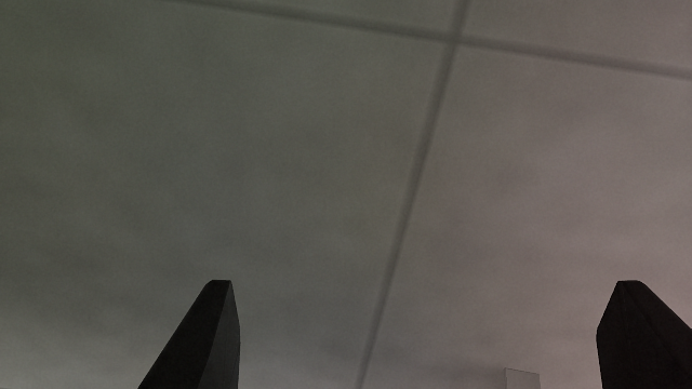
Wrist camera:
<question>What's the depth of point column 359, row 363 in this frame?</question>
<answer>793 mm.</answer>
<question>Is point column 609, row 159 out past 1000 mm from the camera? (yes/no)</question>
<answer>No.</answer>
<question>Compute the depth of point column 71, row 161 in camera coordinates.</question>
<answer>604 mm.</answer>
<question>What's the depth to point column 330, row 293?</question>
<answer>705 mm.</answer>
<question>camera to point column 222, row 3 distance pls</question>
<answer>483 mm.</answer>
